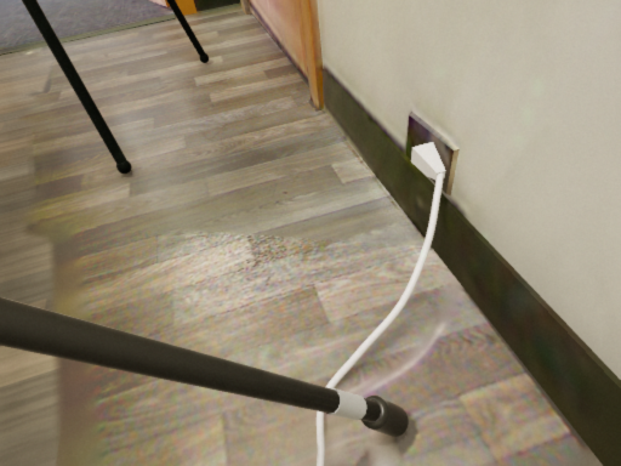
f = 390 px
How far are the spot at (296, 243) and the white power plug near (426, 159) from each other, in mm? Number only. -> 240
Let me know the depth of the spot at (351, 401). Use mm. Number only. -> 327
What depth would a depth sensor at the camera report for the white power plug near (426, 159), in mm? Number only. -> 467
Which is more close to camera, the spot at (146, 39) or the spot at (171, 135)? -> spot at (171, 135)
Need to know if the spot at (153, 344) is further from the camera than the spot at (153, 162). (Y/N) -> N.
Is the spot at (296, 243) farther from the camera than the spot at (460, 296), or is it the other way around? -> spot at (296, 243)
